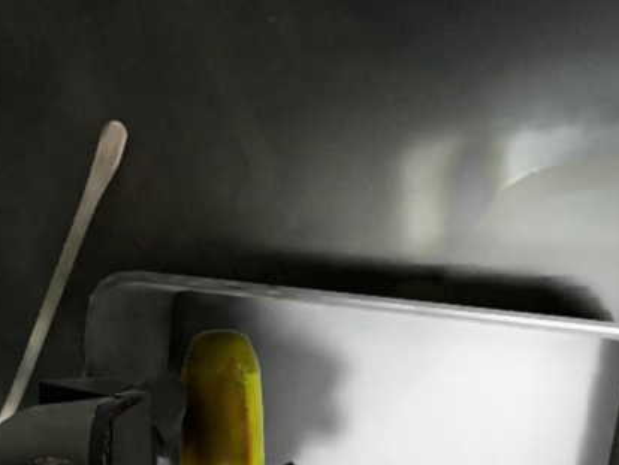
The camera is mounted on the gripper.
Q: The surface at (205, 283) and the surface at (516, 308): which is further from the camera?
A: surface at (516, 308)
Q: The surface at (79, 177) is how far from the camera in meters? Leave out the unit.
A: 0.140
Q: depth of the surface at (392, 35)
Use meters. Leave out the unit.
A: 0.138
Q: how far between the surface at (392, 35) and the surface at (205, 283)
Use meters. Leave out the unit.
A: 0.082
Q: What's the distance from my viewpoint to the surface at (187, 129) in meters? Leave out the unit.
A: 0.139
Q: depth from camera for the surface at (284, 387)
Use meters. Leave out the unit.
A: 0.133
